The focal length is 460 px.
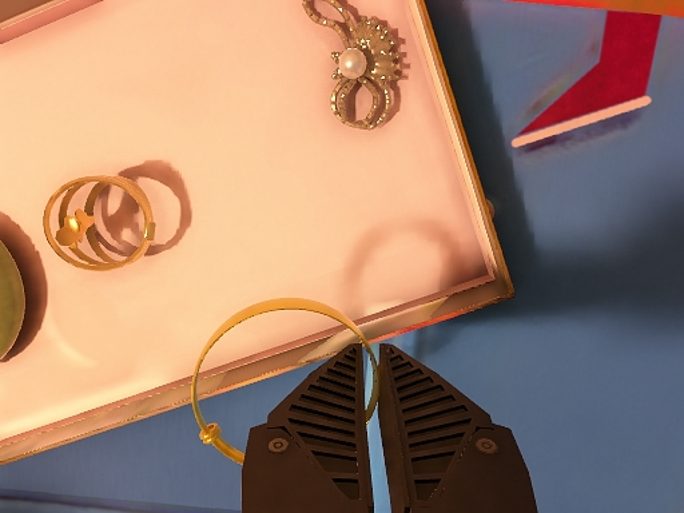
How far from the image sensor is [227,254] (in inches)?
8.36

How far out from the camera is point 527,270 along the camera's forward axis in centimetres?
20.9

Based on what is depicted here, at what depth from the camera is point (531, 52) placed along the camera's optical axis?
0.636 feet

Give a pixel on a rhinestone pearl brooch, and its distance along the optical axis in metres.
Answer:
[349,68], 0.181 metres

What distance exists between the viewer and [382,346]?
0.153 meters

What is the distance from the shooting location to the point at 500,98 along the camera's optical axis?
0.197 meters

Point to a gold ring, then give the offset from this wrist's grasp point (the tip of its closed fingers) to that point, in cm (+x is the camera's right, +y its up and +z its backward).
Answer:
(80, 219), offset (-11.7, 5.7, -3.3)

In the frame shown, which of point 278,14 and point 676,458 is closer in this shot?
point 278,14

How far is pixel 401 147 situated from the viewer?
201 millimetres

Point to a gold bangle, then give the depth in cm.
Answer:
(213,437), 14.9 cm

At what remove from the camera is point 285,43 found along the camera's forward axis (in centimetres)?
19.6

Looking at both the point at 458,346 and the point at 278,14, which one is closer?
the point at 278,14

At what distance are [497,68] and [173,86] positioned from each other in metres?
0.139

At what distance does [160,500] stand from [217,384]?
0.088 m

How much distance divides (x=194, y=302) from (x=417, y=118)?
0.131 meters

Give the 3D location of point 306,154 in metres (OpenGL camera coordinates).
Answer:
(-0.016, 0.045, -0.203)

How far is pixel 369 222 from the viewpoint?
20.7 cm

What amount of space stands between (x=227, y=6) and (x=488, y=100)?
0.384 ft

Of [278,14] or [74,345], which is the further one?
[74,345]

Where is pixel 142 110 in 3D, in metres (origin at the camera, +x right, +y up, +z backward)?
(-0.088, 0.064, -0.203)
